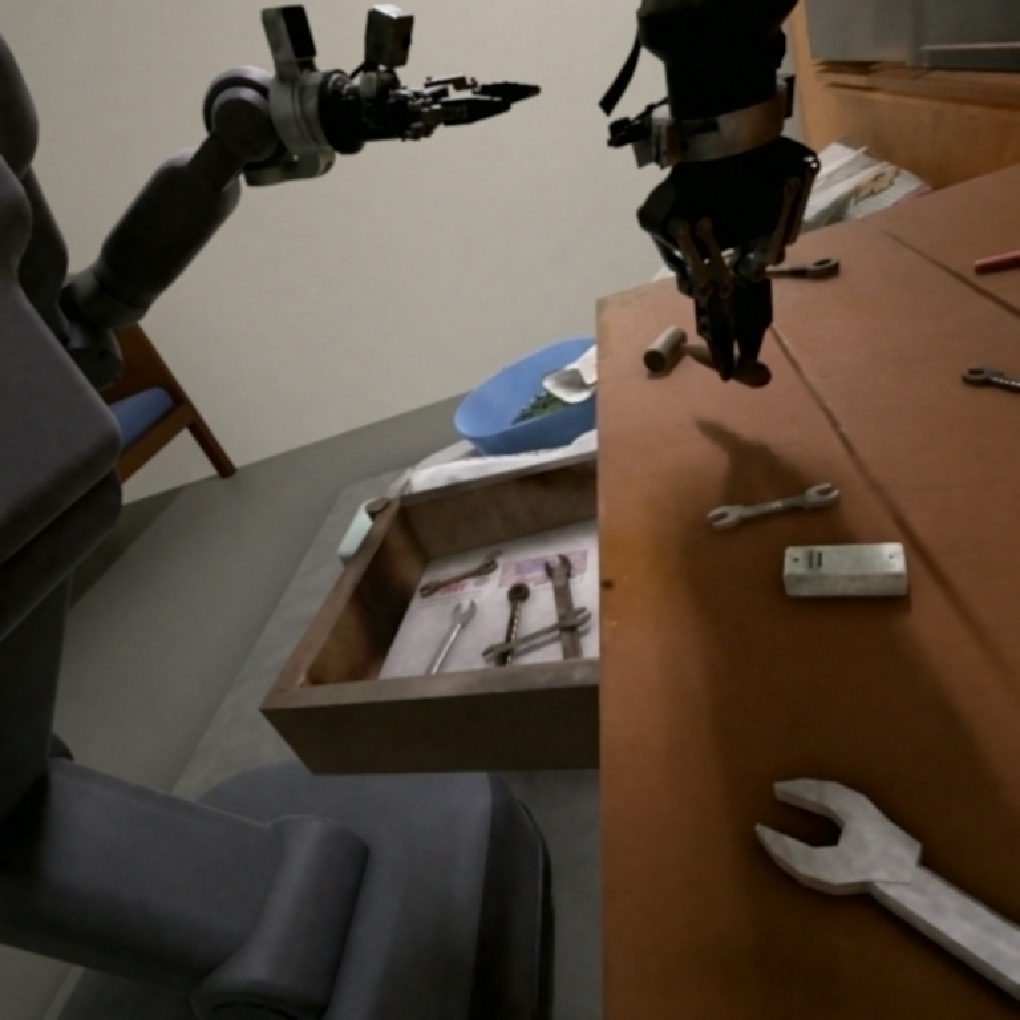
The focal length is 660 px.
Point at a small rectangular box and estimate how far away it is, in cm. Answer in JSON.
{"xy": [851, 571], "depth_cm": 28.7}
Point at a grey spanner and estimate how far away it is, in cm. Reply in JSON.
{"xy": [877, 841], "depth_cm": 20.3}
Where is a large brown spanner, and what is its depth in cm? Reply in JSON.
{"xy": [563, 604], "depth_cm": 54.3}
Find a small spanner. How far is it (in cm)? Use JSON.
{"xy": [813, 496], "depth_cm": 35.2}
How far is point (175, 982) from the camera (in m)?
0.694
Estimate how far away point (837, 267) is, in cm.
60.1
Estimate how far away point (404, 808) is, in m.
0.877
